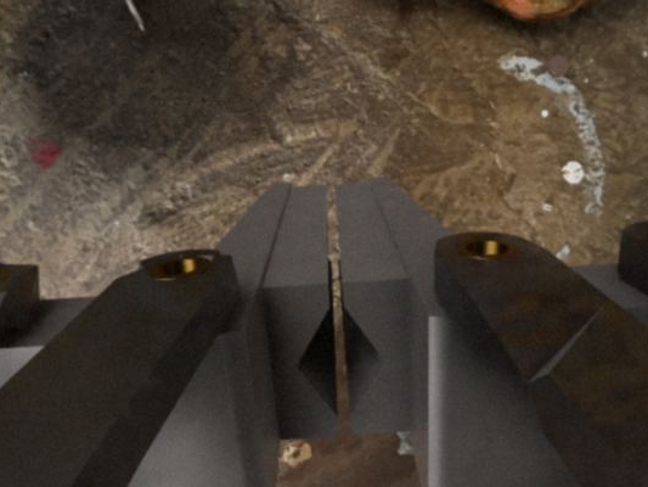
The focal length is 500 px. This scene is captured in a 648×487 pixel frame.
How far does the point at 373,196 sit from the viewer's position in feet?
0.313

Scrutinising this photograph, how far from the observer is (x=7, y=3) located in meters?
0.172

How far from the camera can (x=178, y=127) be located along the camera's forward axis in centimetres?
16.7

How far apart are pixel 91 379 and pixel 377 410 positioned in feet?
0.131

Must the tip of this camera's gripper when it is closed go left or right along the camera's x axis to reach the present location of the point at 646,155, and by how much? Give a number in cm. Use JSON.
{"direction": "right", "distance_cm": 10.6}

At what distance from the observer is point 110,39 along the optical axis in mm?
170

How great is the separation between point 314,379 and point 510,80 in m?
0.141

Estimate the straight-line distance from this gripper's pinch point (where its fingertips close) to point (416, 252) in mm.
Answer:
50

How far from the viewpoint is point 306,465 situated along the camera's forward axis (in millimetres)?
157

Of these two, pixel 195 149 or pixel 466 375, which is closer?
pixel 466 375

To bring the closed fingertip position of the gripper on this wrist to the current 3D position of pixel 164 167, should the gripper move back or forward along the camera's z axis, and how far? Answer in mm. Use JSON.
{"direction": "forward", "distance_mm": 56}

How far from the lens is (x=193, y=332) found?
3.7 cm

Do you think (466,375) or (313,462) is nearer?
(466,375)

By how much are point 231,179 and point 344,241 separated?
0.103 meters

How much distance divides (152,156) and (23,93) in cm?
4.8

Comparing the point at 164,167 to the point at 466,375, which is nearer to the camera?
the point at 466,375

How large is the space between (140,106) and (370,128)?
0.077 metres

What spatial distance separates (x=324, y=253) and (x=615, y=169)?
0.140 metres

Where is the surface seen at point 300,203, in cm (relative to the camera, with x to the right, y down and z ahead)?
(-0.4, -0.7, 9.4)

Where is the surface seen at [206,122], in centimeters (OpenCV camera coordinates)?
(-3.9, -4.0, 16.7)

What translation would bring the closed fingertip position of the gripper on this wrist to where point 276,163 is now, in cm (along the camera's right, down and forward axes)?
(-1.8, -2.4, 5.5)

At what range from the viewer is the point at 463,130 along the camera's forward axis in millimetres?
165

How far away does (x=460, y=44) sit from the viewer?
0.550ft

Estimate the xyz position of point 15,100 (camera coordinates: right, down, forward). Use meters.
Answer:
(-0.102, -0.047, 0.169)

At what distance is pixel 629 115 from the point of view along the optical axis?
16.5 cm
